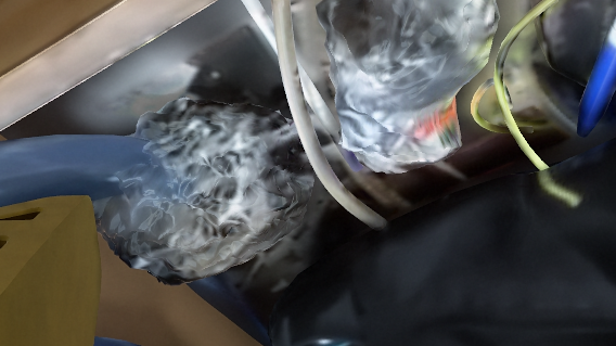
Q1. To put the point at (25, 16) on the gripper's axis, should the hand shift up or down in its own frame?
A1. Move down.

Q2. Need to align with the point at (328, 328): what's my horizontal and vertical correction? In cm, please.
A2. 0.2 cm left and 20.9 cm down, roughly.

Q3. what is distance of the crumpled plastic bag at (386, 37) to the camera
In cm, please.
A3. I'd say 34.7 cm.

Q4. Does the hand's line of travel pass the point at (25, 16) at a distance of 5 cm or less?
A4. no

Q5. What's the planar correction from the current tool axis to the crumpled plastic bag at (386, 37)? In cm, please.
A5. Move 1.7 cm right and 6.5 cm down.

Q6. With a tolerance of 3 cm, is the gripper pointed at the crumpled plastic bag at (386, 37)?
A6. no

